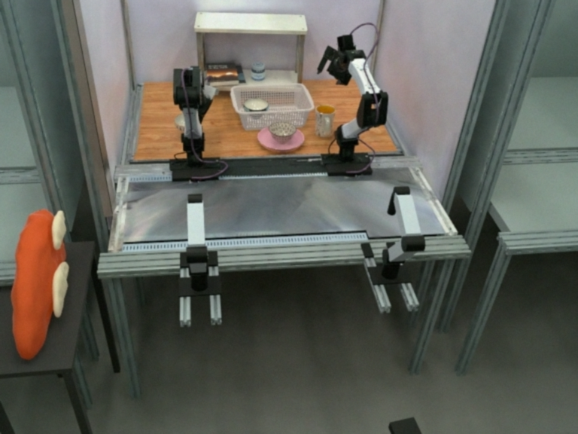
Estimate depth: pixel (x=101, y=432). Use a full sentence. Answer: The image puts pixel (x=101, y=432) at a depth of 2.23 m.
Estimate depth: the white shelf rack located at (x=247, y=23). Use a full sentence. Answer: The image puts the white shelf rack located at (x=247, y=23) at a depth of 2.62 m.
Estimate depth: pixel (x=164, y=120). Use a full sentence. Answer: The image puts pixel (x=164, y=120) at a depth of 2.60 m.
